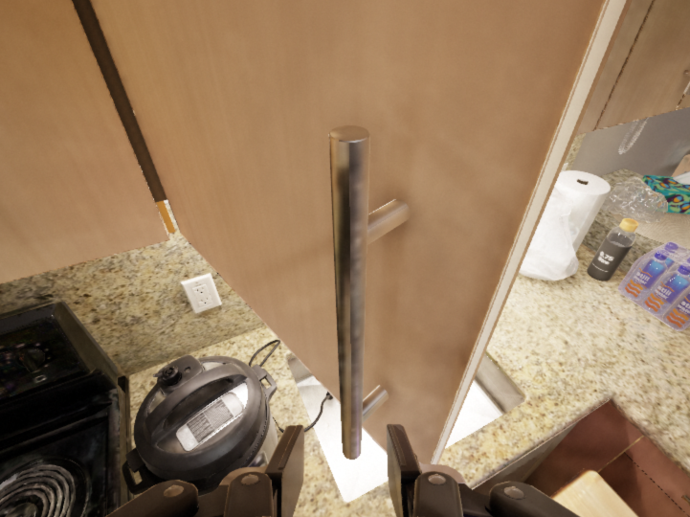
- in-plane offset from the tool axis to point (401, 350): right by 0.029 m; up by 0.030 m
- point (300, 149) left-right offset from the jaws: left by 0.021 m
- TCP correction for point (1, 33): left by 0.283 m; up by 0.269 m
